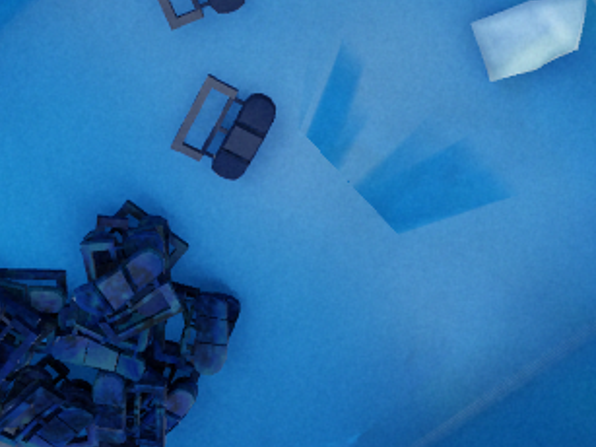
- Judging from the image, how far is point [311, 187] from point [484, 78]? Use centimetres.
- ~6.2 cm
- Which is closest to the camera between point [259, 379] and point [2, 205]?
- Point [2, 205]
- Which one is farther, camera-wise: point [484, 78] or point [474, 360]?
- Point [474, 360]
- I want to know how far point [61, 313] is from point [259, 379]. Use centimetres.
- ~7.3 cm
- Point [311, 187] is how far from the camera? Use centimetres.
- ~26.1 cm
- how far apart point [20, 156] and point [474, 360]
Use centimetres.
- ~16.9 cm
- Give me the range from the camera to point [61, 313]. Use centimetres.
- ~26.5 cm
